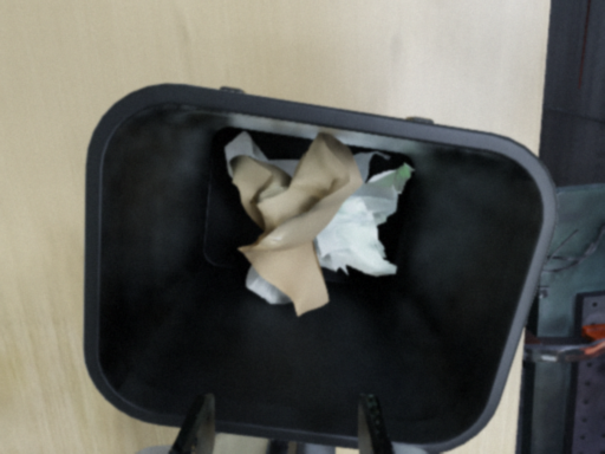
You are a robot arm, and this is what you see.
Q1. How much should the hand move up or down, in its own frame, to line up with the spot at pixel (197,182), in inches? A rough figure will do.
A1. You'd move 3 inches up.

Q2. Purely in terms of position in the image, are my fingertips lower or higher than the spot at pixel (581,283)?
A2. In the image, the fingertips appear lower than the spot at pixel (581,283).

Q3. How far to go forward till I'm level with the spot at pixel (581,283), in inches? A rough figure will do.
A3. It's 11 inches.

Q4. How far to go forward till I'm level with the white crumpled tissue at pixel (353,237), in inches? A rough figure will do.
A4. It's 5 inches.

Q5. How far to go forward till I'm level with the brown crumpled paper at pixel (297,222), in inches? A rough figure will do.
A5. It's 3 inches.

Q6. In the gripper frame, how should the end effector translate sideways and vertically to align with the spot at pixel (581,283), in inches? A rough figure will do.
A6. The gripper should go 12 inches right and 1 inch down.

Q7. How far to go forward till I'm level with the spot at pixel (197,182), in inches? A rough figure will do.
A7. It's 6 inches.

